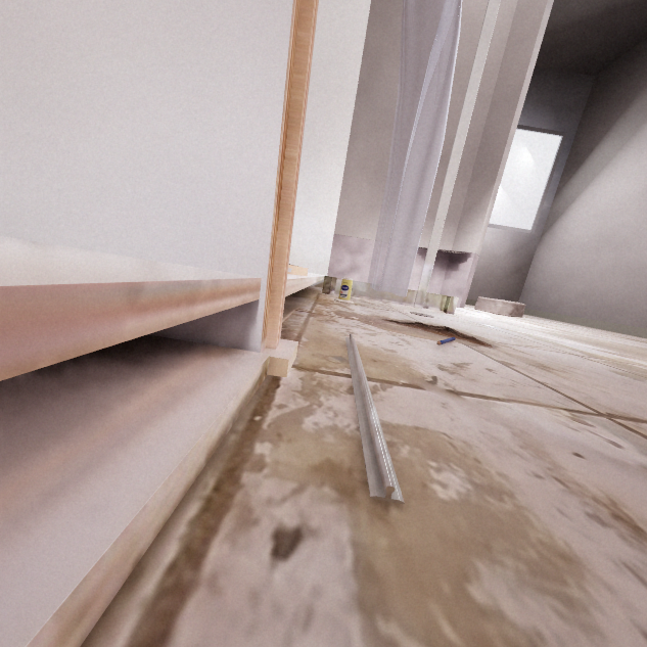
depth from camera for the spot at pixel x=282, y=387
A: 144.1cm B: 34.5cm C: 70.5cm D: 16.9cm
D
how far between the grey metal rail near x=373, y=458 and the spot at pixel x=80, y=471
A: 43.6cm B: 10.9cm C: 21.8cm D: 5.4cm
B
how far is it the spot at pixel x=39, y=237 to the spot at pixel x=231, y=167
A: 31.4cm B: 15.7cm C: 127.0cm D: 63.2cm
B
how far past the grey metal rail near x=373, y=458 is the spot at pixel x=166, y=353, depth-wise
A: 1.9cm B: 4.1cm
B
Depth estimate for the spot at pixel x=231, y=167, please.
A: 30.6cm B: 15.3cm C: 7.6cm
B
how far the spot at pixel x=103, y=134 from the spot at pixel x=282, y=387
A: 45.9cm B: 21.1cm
B
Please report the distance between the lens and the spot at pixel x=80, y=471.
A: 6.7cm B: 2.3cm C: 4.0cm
A
